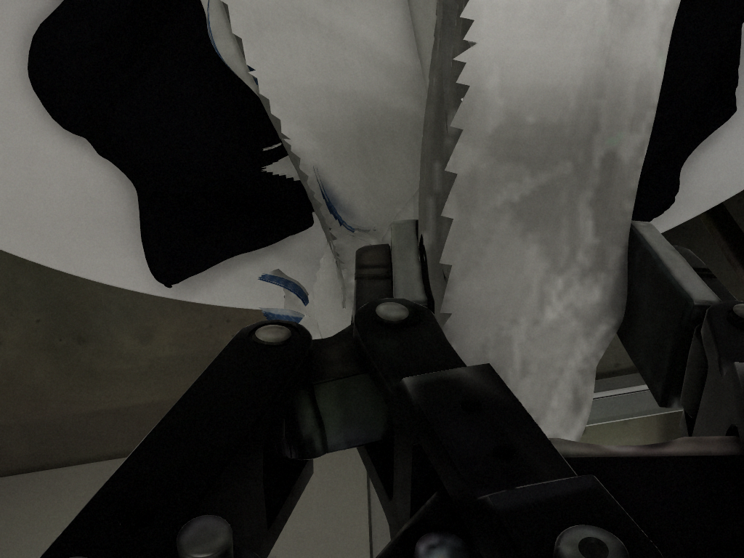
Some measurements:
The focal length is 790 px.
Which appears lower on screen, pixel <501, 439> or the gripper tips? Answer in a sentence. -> Pixel <501, 439> is lower in the shot.
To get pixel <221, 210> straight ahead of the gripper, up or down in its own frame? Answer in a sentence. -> In the gripper's frame, pointing straight at pixel <221, 210> requires the gripper to move down.
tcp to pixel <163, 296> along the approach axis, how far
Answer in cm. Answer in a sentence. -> Counting only the direction the gripper points, pixel <163, 296> is ahead of the jaw tips by 30.5cm.
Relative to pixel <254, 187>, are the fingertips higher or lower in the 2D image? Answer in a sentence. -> The fingertips are lower in the 2D image.
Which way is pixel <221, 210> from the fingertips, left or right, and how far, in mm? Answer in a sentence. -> Centering the tool tip on pixel <221, 210> calls for a sideways translation of 112mm left.
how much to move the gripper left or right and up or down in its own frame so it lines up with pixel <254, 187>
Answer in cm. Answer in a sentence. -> The alignment correction needed for pixel <254, 187> in the end effector's frame is 8.3cm left and 6.8cm down.
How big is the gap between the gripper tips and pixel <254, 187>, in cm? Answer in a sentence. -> Pixel <254, 187> lies roughly 24.7cm from the fingertips.
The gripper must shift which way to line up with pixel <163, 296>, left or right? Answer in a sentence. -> To line up with pixel <163, 296>, the gripper must shift left.
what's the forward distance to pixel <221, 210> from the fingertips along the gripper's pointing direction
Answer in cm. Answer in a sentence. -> Measured along the approach axis, the fingertips are short of pixel <221, 210> by 28.5cm.
